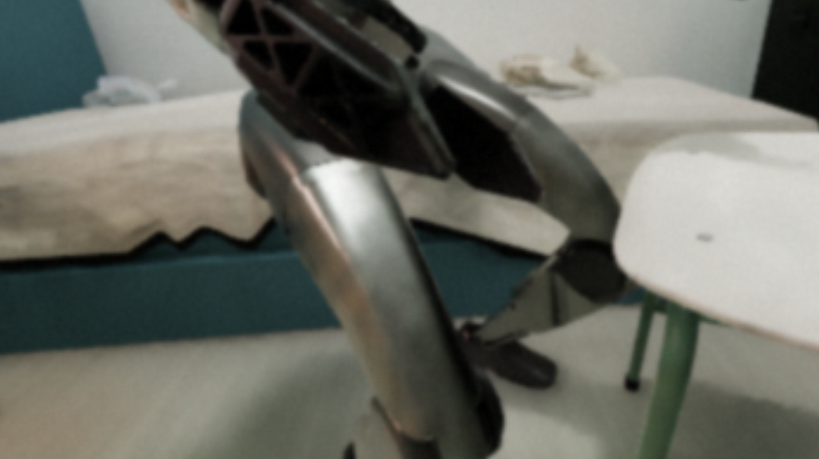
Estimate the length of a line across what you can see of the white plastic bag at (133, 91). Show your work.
True size ≈ 23.4 cm
Opposite edges: (94, 91), (169, 91)
Apparent size = 169 − 94 = 75 px
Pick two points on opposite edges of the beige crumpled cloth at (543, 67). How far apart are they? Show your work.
True size ≈ 34.1 cm
Opposite edges: (500, 67), (617, 67)
Apparent size = 617 − 500 = 117 px
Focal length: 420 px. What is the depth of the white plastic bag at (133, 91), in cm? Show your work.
Depth = focal length × true size ÷ apparent size = 420 × 23.4 ÷ 75 = 131.0 cm
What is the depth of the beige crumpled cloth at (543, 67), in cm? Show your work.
Depth = focal length × true size ÷ apparent size = 420 × 34.1 ÷ 117 = 122.4 cm
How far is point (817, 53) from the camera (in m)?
1.34
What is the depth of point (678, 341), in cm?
25.4
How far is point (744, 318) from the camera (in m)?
0.20
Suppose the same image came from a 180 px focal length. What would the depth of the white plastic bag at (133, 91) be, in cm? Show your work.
Depth = focal length × true size ÷ apparent size = 180 × 23.4 ÷ 75 = 56.2 cm
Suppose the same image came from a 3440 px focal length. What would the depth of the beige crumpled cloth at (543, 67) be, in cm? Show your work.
Depth = focal length × true size ÷ apparent size = 3440 × 34.1 ÷ 117 = 1002.6 cm
